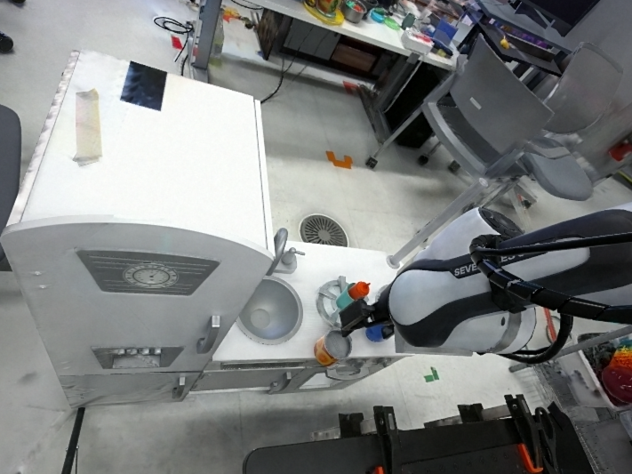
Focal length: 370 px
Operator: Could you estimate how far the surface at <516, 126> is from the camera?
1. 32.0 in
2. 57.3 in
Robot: 2. 57.3 in
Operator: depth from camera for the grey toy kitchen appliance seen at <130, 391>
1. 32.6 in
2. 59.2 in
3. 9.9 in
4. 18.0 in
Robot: 1. 32.6 in
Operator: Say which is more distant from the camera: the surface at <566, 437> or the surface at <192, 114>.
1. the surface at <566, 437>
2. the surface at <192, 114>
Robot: 1. the surface at <566, 437>
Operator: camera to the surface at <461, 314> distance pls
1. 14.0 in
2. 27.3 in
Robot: 1. 14.0 in
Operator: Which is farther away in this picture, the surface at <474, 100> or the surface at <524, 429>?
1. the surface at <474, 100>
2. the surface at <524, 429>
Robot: 1. the surface at <474, 100>
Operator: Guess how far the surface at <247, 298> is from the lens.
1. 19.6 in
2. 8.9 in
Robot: 1. 19.6 in
